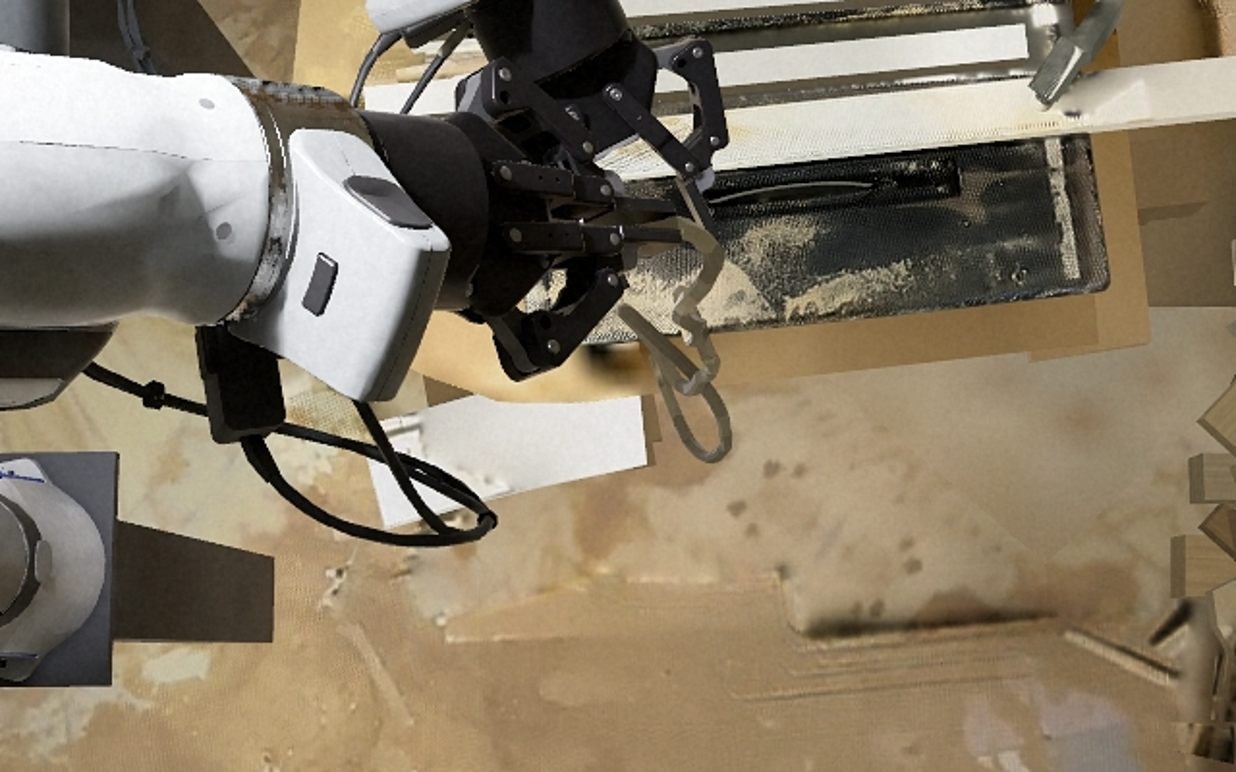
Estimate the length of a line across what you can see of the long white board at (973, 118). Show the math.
True size ≈ 5.2 cm
Opposite edges: (970, 83), (976, 142)
Size in the image = √((976 − 970)² + (142 − 83)²) = 59 px
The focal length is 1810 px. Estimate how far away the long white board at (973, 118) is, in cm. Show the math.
Distance = focal length × true size ÷ size in the image = 1810 × 5.2 ÷ 59 = 159.5 cm
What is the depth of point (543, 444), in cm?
206.9
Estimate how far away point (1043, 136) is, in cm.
156.1
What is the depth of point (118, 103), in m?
0.57
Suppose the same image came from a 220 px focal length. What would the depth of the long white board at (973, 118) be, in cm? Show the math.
Distance = focal length × true size ÷ size in the image = 220 × 5.2 ÷ 59 = 19.4 cm
